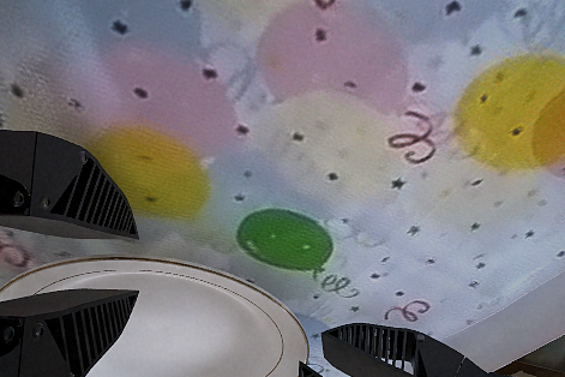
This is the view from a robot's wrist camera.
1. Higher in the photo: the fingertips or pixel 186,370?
The fingertips.
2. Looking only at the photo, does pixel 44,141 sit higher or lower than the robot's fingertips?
Higher.
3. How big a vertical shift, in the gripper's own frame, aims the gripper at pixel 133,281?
Down by 8 mm.
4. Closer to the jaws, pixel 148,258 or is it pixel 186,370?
Pixel 148,258.
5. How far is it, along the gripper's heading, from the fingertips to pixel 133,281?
Approximately 40 mm.
